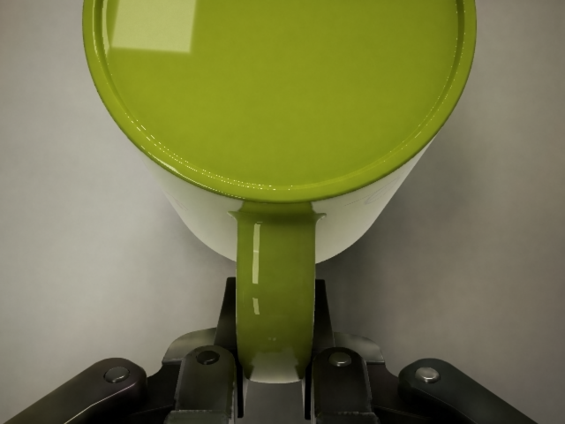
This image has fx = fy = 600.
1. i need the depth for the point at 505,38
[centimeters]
Roughly 24.2 centimeters
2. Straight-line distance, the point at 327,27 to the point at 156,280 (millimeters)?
Roughly 136 millimeters
